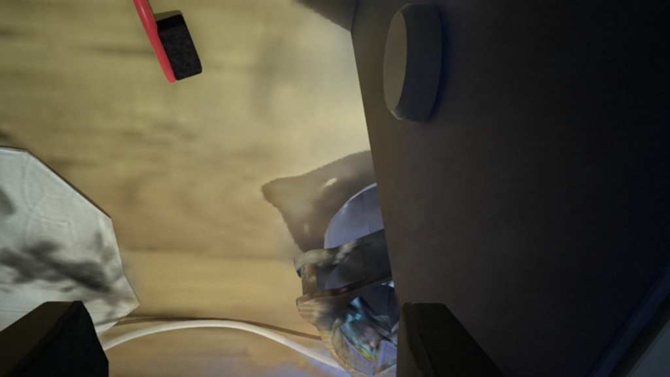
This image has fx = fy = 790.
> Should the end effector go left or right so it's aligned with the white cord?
Pretty sure it's left.
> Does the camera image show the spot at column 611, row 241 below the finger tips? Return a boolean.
False.
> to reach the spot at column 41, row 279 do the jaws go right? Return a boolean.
false
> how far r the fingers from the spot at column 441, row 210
Around 4.1 inches to the spot at column 441, row 210.
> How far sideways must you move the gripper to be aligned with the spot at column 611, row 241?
Approximately 1.9 inches to the right.
